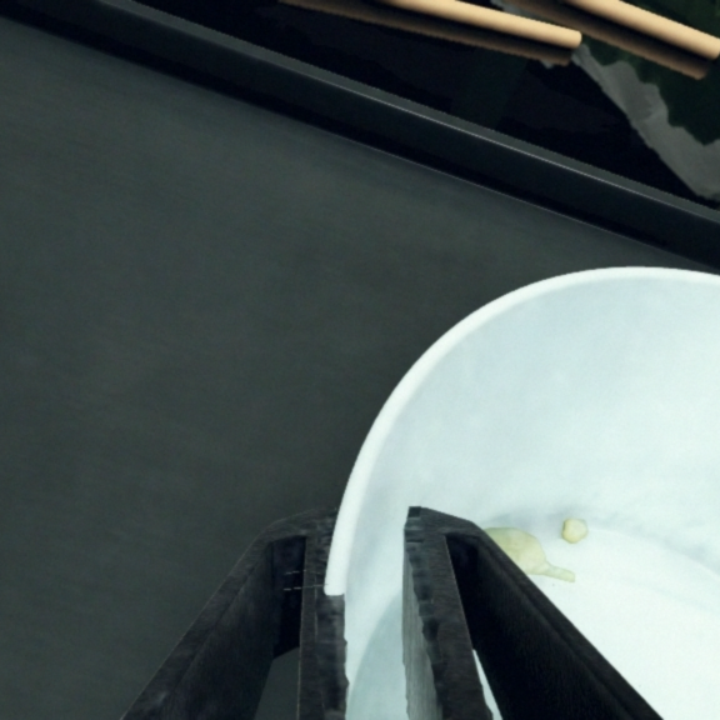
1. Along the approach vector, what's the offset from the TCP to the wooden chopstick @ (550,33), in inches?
8.4 inches
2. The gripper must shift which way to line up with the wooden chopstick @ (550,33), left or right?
right
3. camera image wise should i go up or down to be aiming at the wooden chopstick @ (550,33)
up
